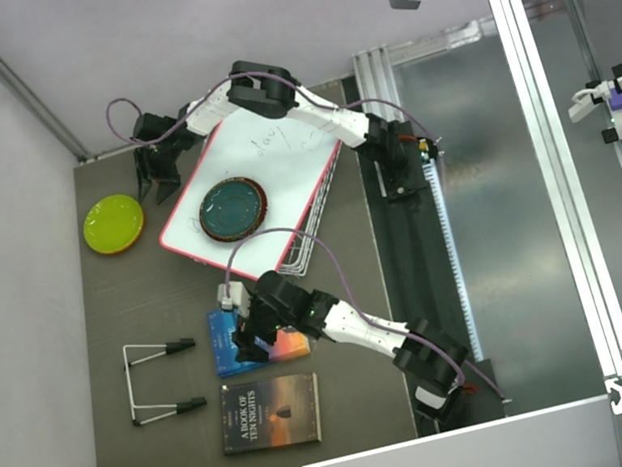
Estimate the camera's range to the point at (x=452, y=362).
A) 1.9 m
B) 3.4 m
C) 6.1 m
A

Looking at this photo, what's the depth of the green plate located at (x=125, y=213)?
A) 2.8 m
B) 1.6 m
A

Depth estimate for the white wire dish rack located at (x=308, y=224), please.
A) 2.5 m
B) 4.4 m
C) 1.4 m
A

Depth reading at the teal plate located at (x=221, y=215)?
A) 8.7 m
B) 2.5 m
C) 4.7 m
D) 1.4 m
B

Find the distance between the point at (x=98, y=380) and the camera.
A) 2.6 m
B) 3.9 m
A

Find the depth of the point at (x=587, y=347).
A) 2.3 m
B) 4.3 m
A

